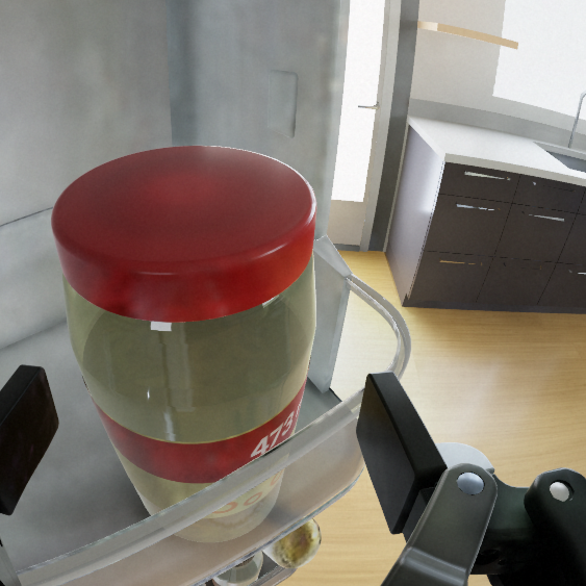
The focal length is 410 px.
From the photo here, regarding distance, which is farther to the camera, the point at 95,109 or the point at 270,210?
the point at 95,109

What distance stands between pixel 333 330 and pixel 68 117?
19.2 cm

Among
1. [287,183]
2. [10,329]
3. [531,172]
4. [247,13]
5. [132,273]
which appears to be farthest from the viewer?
[531,172]

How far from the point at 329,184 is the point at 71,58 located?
0.161 m

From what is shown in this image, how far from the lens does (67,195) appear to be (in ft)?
0.270

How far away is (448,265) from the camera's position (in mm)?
1932

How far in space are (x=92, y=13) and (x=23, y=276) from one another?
170 mm

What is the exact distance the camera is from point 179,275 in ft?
0.217

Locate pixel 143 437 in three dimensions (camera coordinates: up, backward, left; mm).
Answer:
(-38, -94, 37)

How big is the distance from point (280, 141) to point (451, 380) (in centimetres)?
183.6

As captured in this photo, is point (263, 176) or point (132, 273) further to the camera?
point (263, 176)

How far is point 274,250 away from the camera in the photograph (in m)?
0.073

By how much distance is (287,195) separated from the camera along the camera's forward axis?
0.291 ft

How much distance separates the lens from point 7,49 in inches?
5.73

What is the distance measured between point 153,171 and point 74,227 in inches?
1.19

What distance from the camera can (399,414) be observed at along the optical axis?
86 millimetres

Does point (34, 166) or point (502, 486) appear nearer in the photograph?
point (502, 486)

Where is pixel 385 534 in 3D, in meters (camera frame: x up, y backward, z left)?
(-0.838, -1.224, -0.345)

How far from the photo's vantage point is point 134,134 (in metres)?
0.230

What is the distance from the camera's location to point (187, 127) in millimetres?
252

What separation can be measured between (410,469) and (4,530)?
0.644ft

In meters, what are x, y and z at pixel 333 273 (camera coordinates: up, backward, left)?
(0.009, -0.189, -0.019)

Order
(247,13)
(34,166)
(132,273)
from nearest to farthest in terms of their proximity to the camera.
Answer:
(132,273)
(247,13)
(34,166)
